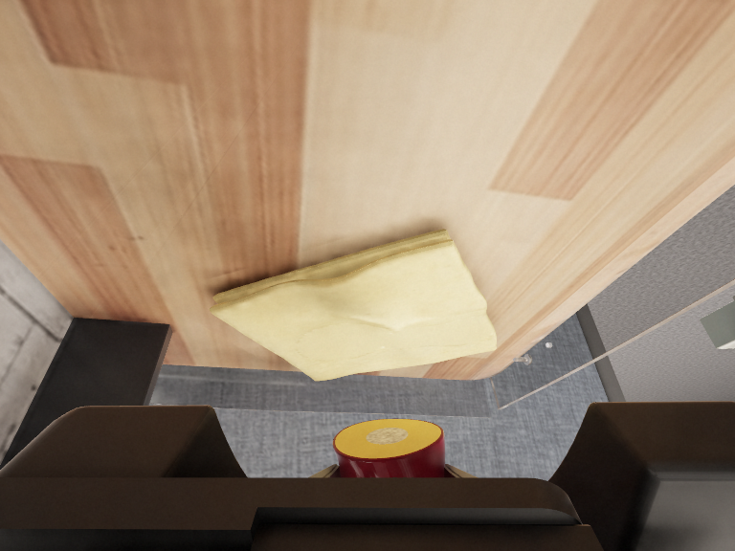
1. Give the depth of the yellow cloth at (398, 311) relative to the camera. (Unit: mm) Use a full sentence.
The yellow cloth at (398, 311) appears at a camera distance of 168 mm.
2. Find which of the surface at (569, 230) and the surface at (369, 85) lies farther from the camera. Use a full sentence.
Between the surface at (569, 230) and the surface at (369, 85), the greater distance from the camera belongs to the surface at (569, 230).
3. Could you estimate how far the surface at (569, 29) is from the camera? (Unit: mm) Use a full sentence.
Along the camera's viewing axis, the surface at (569, 29) is 86 mm out.
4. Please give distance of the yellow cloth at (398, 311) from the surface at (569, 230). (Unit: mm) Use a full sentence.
The 3D distance between the yellow cloth at (398, 311) and the surface at (569, 230) comes to 75 mm.
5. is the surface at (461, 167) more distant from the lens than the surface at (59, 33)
yes
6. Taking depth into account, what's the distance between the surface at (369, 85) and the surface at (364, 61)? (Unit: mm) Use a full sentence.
As the crow flies, the surface at (369, 85) to the surface at (364, 61) is 6 mm.
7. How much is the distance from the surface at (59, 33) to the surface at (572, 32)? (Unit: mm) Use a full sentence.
The estimated distance from the surface at (572, 32) to the surface at (59, 33) is 116 mm.
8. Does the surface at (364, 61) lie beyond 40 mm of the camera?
yes
